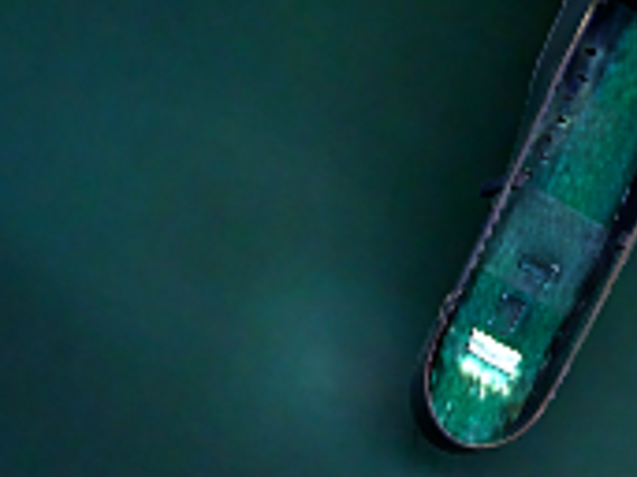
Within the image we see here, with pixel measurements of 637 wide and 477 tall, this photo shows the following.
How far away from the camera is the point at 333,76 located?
211.5 cm

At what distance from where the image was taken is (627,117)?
2106mm

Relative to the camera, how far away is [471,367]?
207.6 centimetres

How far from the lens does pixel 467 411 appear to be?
2.074 m

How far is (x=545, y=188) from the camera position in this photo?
209.3 centimetres

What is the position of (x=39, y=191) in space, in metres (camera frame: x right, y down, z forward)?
(-0.079, -0.013, 2.060)

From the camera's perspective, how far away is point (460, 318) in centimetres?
207.8

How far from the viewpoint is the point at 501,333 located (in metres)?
2.080

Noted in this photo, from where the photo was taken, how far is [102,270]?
2.060 meters

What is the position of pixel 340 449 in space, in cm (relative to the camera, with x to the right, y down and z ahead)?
(0.6, 6.0, 207.5)

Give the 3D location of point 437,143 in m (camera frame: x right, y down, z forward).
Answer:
(0.035, -0.028, 2.123)

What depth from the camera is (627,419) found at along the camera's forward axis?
2.120m
